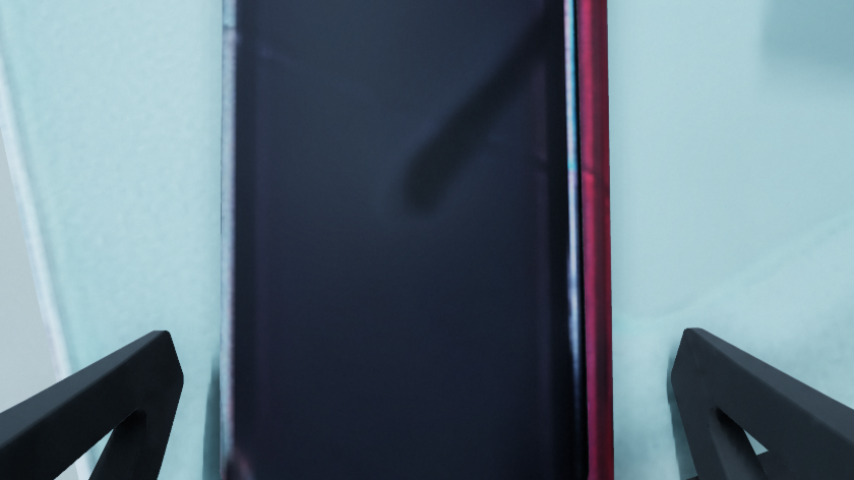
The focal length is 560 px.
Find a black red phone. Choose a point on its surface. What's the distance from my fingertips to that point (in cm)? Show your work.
Where the fingertips would meet: pixel (425, 353), depth ≈ 11.1 cm
Black red phone: pixel (380, 241), depth ≈ 11.8 cm
Forward = object depth - fingertip depth = 11.8 - 11.1 = 0.7 cm
Right of the fingertips ≈ -0.9 cm
Down from the fingertips ≈ -2.2 cm
Total distance = √(forward² + right² + down²) = √(0.7² + (-0.9)² + (-2.2)²) = 2.5 cm
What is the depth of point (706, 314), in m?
0.122
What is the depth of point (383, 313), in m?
0.117
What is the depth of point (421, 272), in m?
0.118
